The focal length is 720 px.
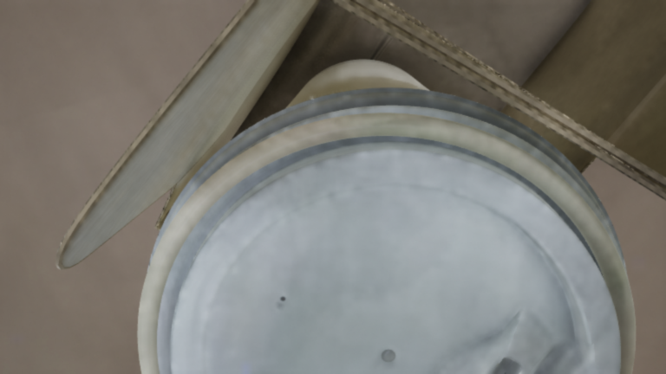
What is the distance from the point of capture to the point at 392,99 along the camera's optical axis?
12.2 centimetres

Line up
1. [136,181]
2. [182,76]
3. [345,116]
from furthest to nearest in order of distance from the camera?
1. [182,76]
2. [345,116]
3. [136,181]

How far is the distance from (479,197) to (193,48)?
7.34 inches

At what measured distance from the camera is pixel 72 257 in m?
0.077

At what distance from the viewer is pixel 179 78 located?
28.0cm

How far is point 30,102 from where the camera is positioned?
284mm

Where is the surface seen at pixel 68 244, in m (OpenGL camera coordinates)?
(-0.025, -0.006, -0.069)

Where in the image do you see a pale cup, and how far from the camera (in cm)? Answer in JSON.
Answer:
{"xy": [364, 128], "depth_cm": 11.5}

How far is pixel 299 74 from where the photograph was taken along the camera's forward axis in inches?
10.89

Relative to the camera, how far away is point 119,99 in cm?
28.3

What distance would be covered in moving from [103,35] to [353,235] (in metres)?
0.192

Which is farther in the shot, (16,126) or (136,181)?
(16,126)

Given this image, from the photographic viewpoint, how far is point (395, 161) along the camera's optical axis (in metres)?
0.114

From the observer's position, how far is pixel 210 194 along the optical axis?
4.66 inches

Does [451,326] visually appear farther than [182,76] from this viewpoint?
No

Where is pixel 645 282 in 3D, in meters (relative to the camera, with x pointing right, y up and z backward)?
(0.133, -0.041, -0.304)

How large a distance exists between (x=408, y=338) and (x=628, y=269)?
208 millimetres
